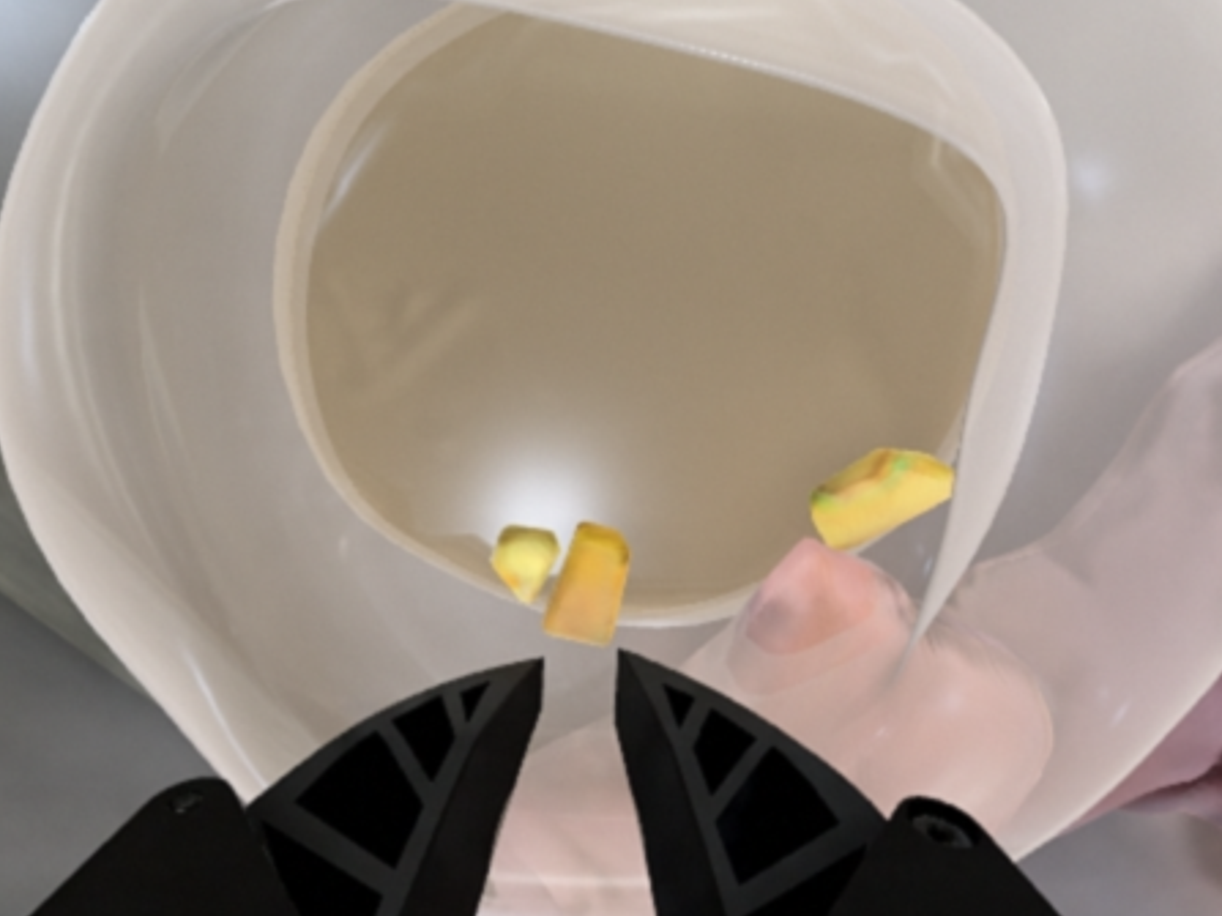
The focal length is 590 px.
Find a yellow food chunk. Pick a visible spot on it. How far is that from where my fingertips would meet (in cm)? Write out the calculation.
Where the fingertips would meet: at (577, 687), depth ≈ 11.7 cm
Yellow food chunk: at (567, 616), depth ≈ 13.3 cm
Forward = object depth − fingertip depth = 13.3 − 11.7 = 1.6 cm
Right of the fingertips ≈ -0.3 cm
Down from the fingertips ≈ -0.8 cm
Straight-line distance = √(forward² + right² + down²) = √(1.6² + (-0.3)² + (-0.8)²) = 1.8 cm
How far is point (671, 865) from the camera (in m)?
0.073
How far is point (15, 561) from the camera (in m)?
0.136
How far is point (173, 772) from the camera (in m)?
0.184
